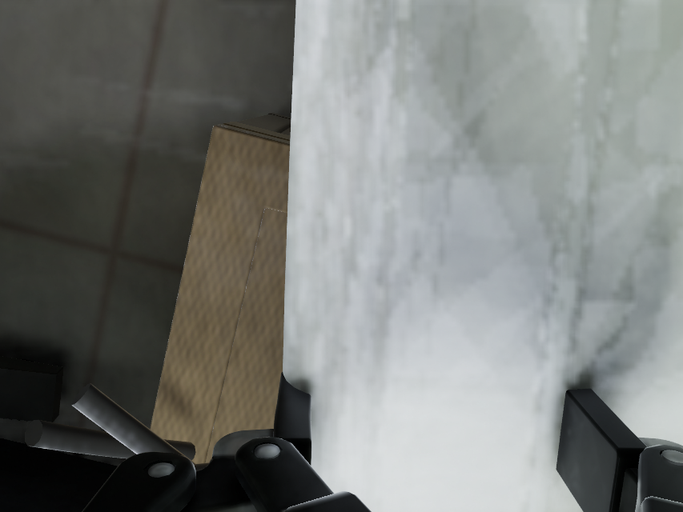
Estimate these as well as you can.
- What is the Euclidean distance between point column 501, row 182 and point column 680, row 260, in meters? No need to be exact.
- 0.05m
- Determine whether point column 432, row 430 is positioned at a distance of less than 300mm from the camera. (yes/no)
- yes
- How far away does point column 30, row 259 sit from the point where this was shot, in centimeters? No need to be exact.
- 87cm
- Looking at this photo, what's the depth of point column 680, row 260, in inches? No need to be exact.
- 6in
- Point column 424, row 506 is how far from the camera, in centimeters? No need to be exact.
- 15cm
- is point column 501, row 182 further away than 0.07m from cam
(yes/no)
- yes
